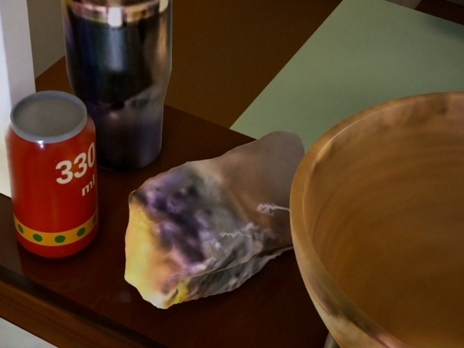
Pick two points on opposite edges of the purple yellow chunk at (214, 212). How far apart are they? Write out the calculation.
Physical size ≈ 9.9 cm
Endpoints: (196, 161), (240, 285)
Size in the image = sqrt((240 - 196)^2 + (285 - 161)^2) = 132 px
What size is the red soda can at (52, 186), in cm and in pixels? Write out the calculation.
Physical size ≈ 12.8 cm
Endpoints: (47, 90), (56, 258)
Size in the image = sqrt((56 - 47)^2 + (258 - 90)^2) = 168 px
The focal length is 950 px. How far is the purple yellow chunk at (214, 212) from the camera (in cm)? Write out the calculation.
Distance = focal length * physical size / size in the image = 950 * 9.9 / 132 = 71.2 cm
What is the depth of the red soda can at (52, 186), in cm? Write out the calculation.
Distance = focal length * physical size / size in the image = 950 * 12.8 / 168 = 72.4 cm
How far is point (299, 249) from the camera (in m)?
0.571
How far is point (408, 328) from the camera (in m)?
0.676
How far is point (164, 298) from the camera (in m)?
0.657
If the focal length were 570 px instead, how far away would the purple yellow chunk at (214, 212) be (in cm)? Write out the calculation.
Distance = focal length * physical size / size in the image = 570 * 9.9 / 132 = 42.8 cm
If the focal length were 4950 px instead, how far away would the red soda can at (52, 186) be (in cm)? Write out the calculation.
Distance = focal length * physical size / size in the image = 4950 * 12.8 / 168 = 377.1 cm
